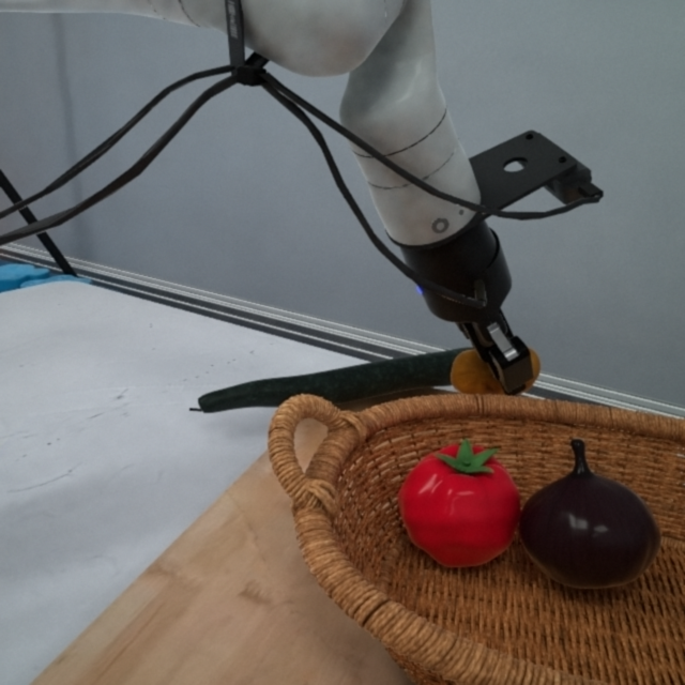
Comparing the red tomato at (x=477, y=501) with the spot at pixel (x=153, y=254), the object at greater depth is the spot at pixel (x=153, y=254).
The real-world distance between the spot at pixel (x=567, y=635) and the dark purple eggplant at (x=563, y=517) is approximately 7 cm.
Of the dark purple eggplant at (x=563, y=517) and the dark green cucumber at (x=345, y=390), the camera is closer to the dark purple eggplant.
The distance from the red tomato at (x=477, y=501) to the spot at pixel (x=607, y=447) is 15 cm.
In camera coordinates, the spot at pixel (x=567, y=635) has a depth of 38 cm.
